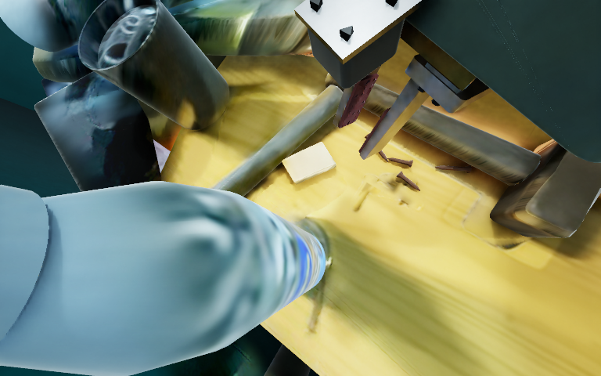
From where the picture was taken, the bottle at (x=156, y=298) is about 1.8 inches away.
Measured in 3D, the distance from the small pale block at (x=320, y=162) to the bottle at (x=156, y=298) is 8.1 inches.
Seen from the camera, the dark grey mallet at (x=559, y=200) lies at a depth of 6.3 inches.
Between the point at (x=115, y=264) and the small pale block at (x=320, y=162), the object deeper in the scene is the small pale block at (x=320, y=162).
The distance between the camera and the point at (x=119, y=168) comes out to 10.5 inches.
